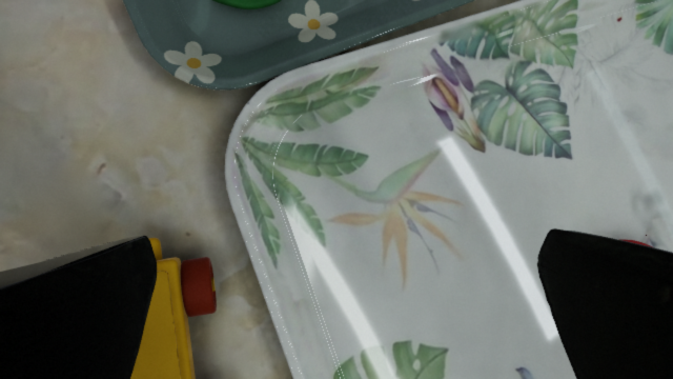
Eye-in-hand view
For the fingertips to be even with the spot at pixel <417, 123>, the arm must advance 0.156 m.
Measured sideways from the fingers, the position of the spot at pixel <212, 100> is 0.071 m to the left.
The camera is separated from the spot at pixel <212, 100> by 0.275 m.
The forward distance from the fingertips along the gripper's pointing direction to the spot at pixel <78, 38> is 0.165 m.
